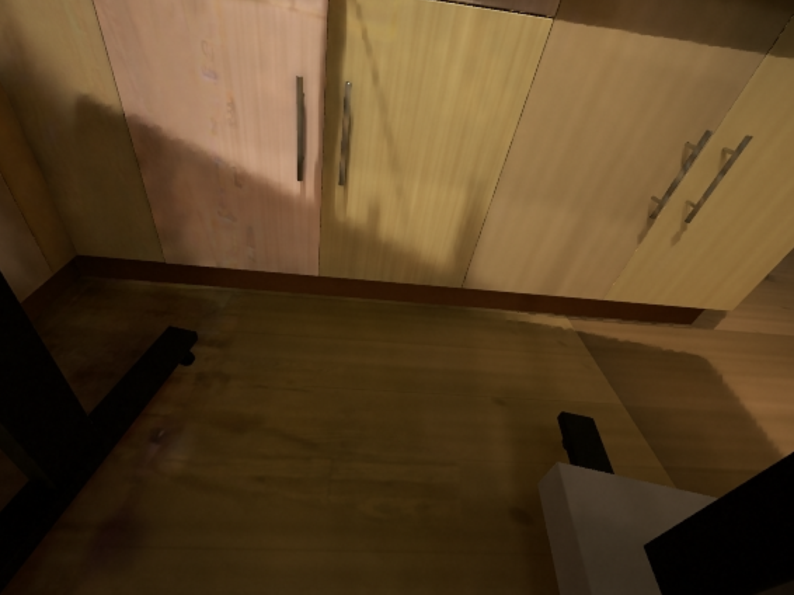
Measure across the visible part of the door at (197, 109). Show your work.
Real span ≈ 40.2 cm
Edge pixels: (122, 107), (323, 115)
Apparent span = √((323 - 122)² + (115 - 107)²) = 201 px
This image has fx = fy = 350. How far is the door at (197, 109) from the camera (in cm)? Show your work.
Depth = focal length × real span / apparent span = 350 × 40.2 / 201 = 70.0 cm
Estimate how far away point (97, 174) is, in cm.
78.4
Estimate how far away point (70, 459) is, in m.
0.535
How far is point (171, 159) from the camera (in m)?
0.764
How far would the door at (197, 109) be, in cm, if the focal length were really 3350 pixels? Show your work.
Depth = focal length × real span / apparent span = 3350 × 40.2 / 201 = 670.0 cm
